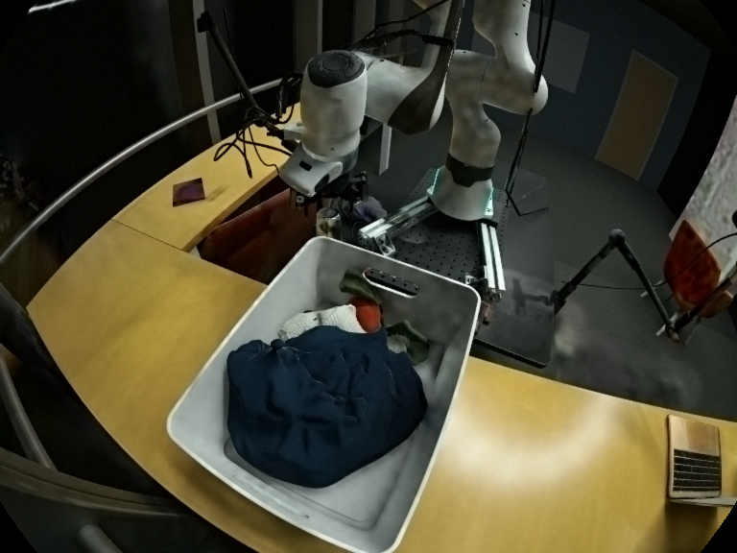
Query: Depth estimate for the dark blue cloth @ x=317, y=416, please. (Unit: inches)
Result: 12.4 inches from the camera.
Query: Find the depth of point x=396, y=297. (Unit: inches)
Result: The depth is 20.1 inches.
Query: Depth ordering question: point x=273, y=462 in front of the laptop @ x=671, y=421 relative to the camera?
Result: yes
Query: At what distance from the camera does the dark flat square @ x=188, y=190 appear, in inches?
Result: The camera is 34.7 inches from the dark flat square @ x=188, y=190.
